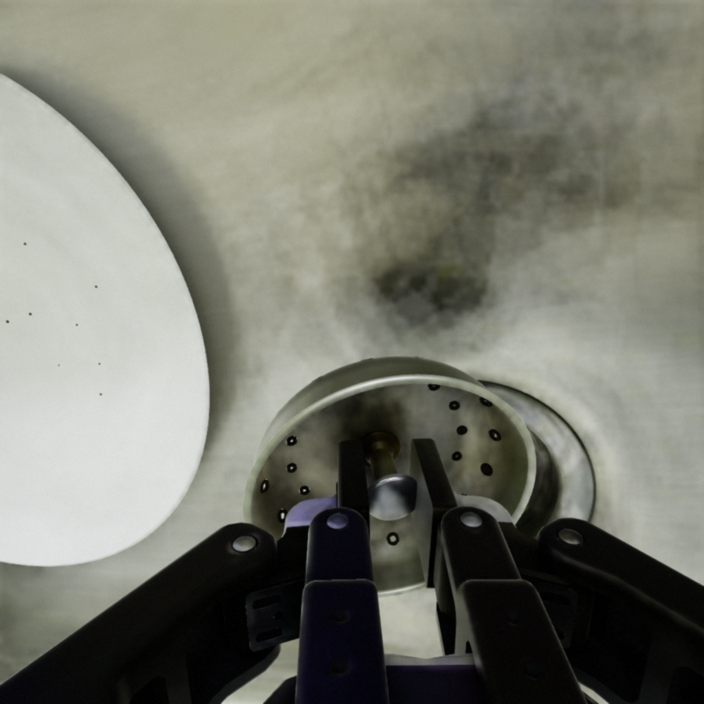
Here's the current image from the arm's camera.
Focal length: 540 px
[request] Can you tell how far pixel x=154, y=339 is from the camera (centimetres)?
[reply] The depth is 22.4 centimetres.
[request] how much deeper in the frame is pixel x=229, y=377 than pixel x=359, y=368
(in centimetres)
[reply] Roughly 10.9 centimetres farther from the camera.
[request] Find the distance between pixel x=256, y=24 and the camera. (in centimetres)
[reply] Roughly 18.5 centimetres.
